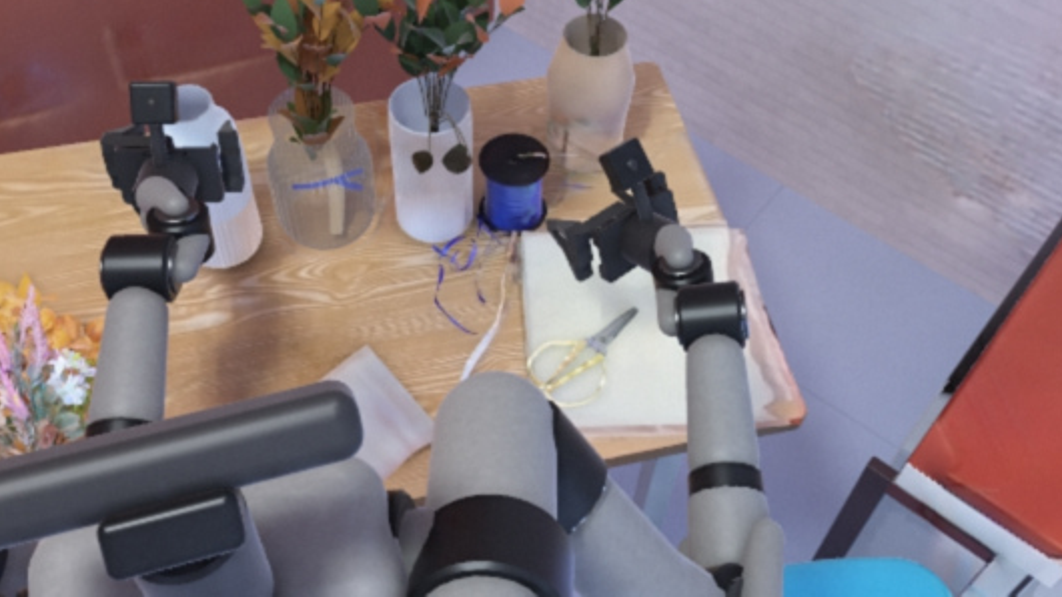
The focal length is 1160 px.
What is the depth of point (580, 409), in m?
1.32
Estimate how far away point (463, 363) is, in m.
1.36
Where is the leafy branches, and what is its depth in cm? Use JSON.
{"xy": [445, 39], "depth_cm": 118.1}
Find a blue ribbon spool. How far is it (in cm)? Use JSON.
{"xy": [505, 177], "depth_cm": 140.3}
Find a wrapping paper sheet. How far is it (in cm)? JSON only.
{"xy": [790, 415], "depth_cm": 133.0}
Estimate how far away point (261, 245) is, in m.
1.45
